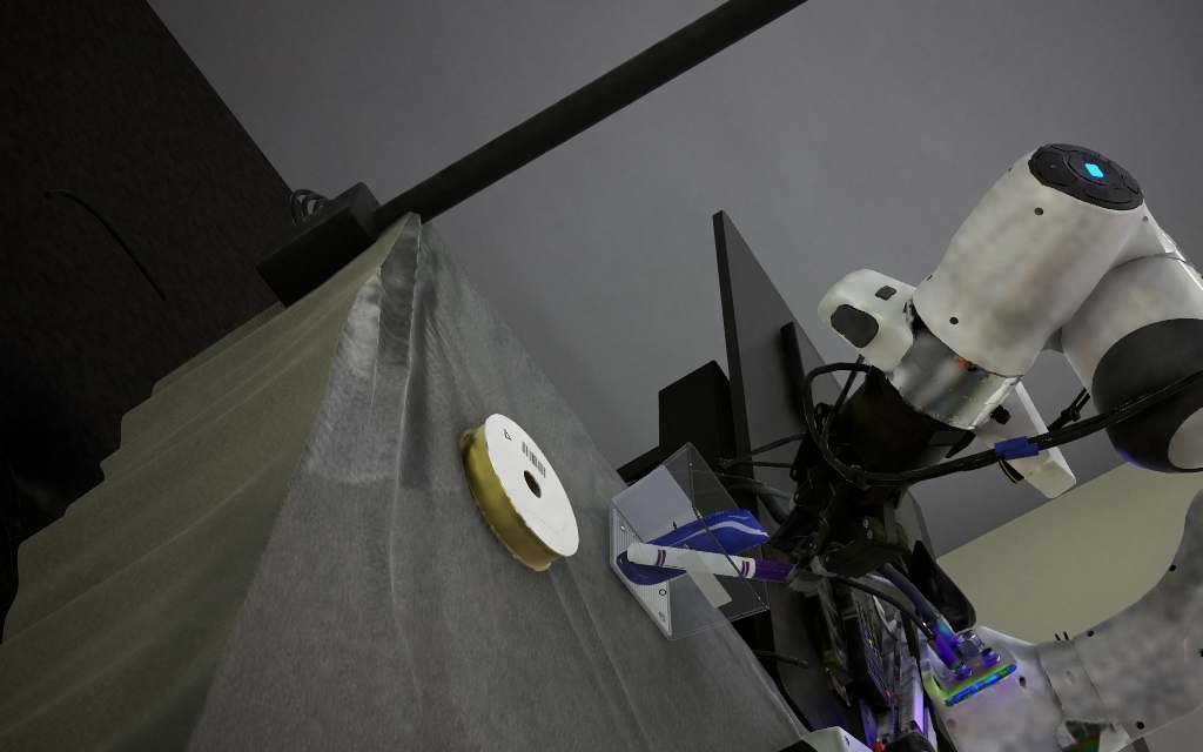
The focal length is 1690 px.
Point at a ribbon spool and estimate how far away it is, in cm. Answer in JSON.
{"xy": [502, 477], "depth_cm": 100.5}
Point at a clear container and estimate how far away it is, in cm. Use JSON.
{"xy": [685, 488], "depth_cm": 115.7}
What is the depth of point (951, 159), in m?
3.00
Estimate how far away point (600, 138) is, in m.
3.00
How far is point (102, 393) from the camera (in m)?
2.13
